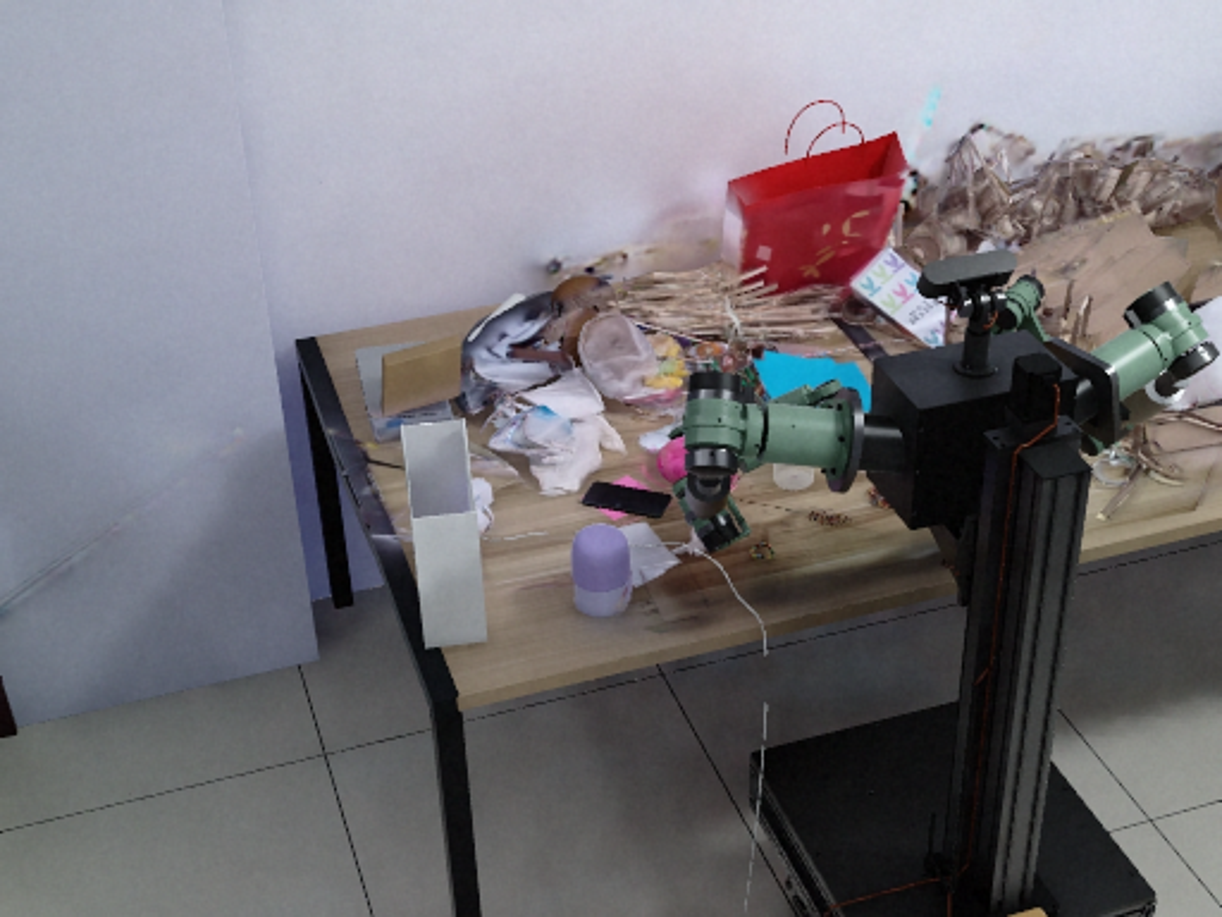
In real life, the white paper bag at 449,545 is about 0.4 metres long.
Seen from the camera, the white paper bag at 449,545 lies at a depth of 3.0 metres.
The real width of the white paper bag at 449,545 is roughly 0.1 metres.
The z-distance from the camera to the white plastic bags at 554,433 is 3.6 metres.
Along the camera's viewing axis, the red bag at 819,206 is 3.9 metres out.
